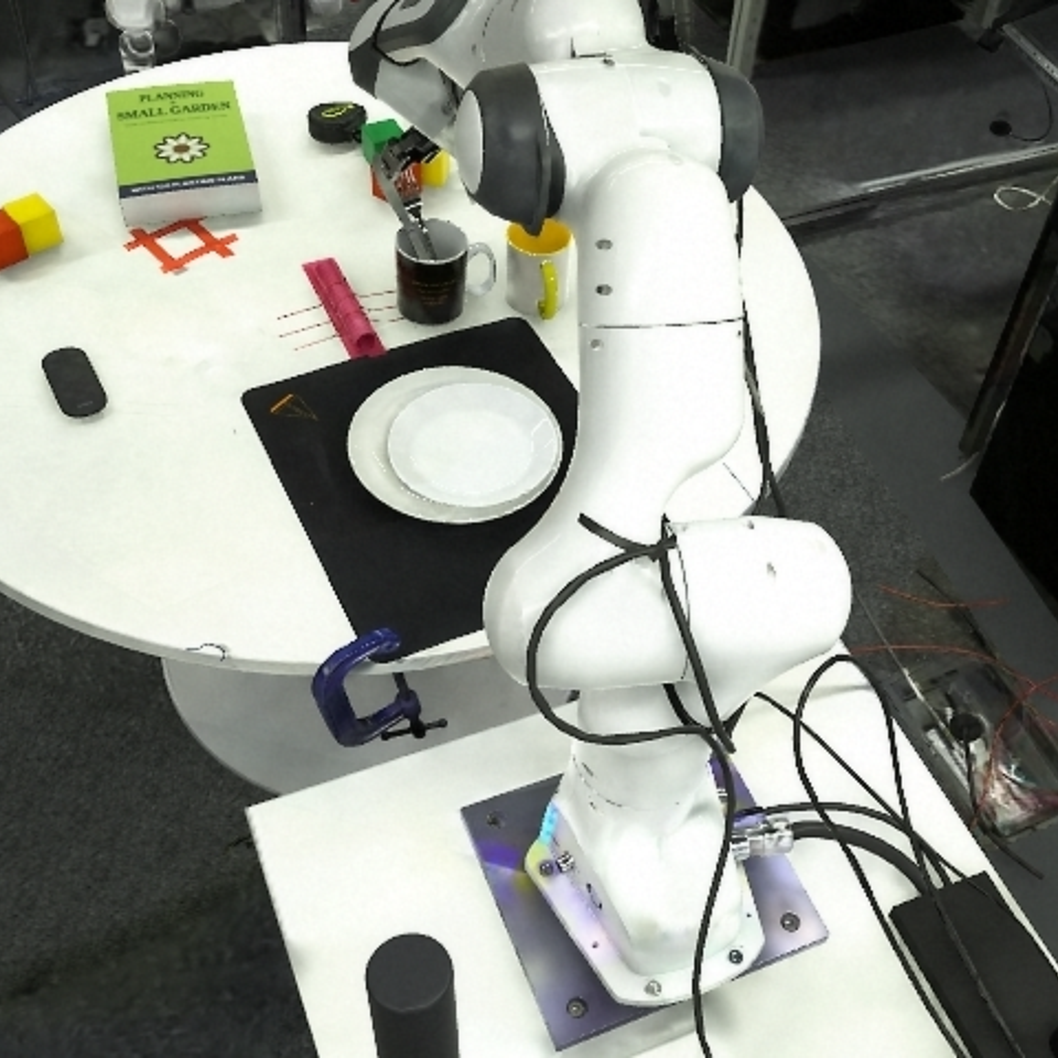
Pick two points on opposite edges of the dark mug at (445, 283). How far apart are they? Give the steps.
Physical size ≈ 12.6 cm
Edge pixels: (445, 220), (445, 324)
Apparent size = 324 - 220 = 104 px
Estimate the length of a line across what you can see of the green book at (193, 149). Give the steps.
Physical size ≈ 17.6 cm
Edge pixels: (114, 160), (248, 143)
Apparent size = √((248 - 114)² + (160 - 143)²) = 135 px
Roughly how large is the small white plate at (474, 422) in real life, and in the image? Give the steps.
Physical size ≈ 18.9 cm
Edge pixels: (387, 445), (557, 445)
Apparent size = 557 - 387 = 170 px
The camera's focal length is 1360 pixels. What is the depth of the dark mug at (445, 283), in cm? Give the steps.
Depth = focal length · physical size / apparent size = 1360 · 12.6 / 104 = 164.8 cm
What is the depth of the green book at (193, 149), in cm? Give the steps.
Depth = focal length · physical size / apparent size = 1360 · 17.6 / 135 = 177.3 cm
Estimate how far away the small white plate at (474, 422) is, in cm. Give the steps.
Depth = focal length · physical size / apparent size = 1360 · 18.9 / 170 = 151.2 cm
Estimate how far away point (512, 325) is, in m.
1.71
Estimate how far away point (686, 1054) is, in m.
1.10
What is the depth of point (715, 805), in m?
1.11
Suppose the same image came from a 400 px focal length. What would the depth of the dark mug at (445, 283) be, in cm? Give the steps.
Depth = focal length · physical size / apparent size = 400 · 12.6 / 104 = 48.5 cm
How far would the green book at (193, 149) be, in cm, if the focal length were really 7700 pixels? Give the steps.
Depth = focal length · physical size / apparent size = 7700 · 17.6 / 135 = 1003.9 cm
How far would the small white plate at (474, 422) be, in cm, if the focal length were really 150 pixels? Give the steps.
Depth = focal length · physical size / apparent size = 150 · 18.9 / 170 = 16.7 cm
